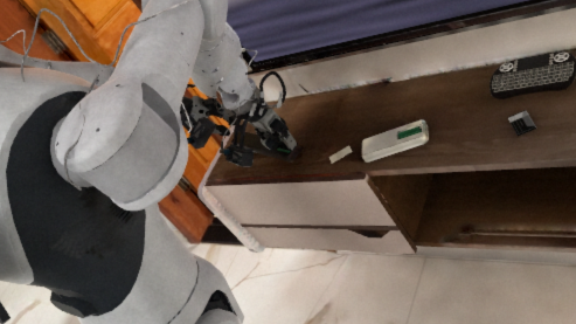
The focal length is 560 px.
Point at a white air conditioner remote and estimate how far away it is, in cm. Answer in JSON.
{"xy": [372, 149], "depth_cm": 113.4}
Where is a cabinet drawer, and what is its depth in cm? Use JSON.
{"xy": [300, 206], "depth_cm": 131.2}
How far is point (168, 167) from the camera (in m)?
0.642
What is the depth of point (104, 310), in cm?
85.8
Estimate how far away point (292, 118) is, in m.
1.407
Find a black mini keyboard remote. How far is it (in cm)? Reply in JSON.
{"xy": [540, 75], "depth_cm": 101.6}
